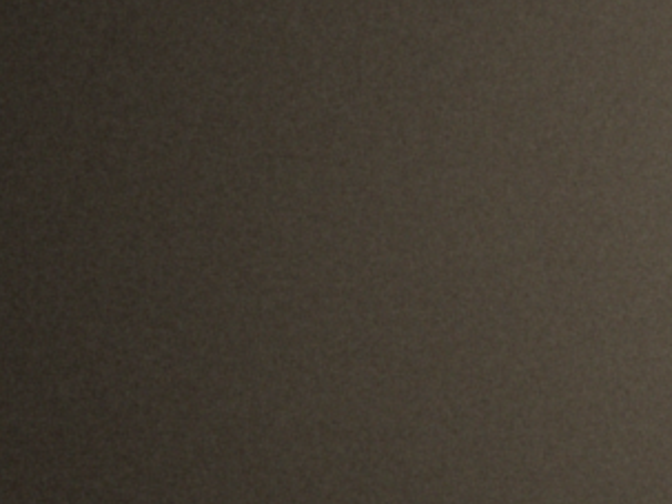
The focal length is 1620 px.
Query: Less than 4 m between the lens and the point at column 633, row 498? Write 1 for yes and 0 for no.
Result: 1
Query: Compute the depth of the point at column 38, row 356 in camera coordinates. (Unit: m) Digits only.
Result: 2.00
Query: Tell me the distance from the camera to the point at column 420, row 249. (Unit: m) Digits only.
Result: 1.83
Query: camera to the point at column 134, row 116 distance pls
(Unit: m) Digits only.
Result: 1.84
